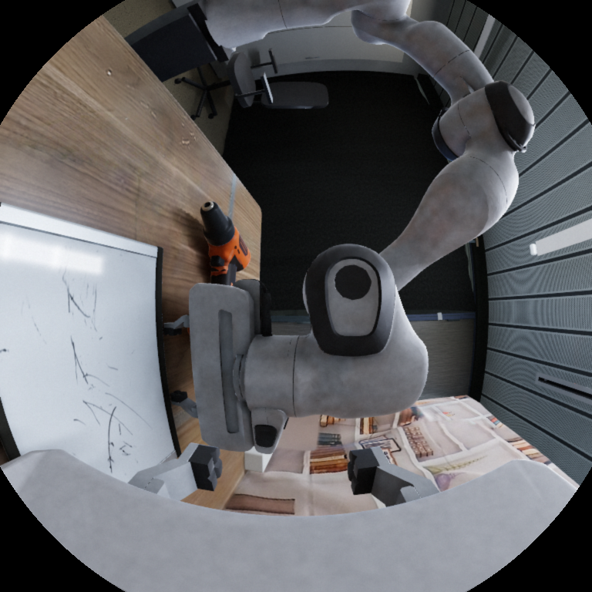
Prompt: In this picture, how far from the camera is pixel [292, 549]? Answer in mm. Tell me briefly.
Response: Pixel [292, 549] sits 33mm from the camera.

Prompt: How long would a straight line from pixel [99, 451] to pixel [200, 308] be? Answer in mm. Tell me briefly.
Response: Straight-line distance, pixel [99, 451] to pixel [200, 308]: 186mm.

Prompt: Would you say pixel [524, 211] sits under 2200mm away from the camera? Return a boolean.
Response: true

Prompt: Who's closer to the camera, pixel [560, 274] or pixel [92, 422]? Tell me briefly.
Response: Of pixel [92, 422] and pixel [560, 274], the one nearer the lens is pixel [92, 422].

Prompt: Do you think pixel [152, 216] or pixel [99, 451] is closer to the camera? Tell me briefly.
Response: Of pixel [152, 216] and pixel [99, 451], nearest the camera position is pixel [99, 451].

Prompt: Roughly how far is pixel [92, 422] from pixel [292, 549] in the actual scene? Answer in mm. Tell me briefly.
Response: A straight line from pixel [92, 422] to pixel [292, 549] would be 210mm long.

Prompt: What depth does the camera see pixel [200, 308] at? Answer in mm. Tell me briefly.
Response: The estimated depth of pixel [200, 308] from the camera is 238mm.

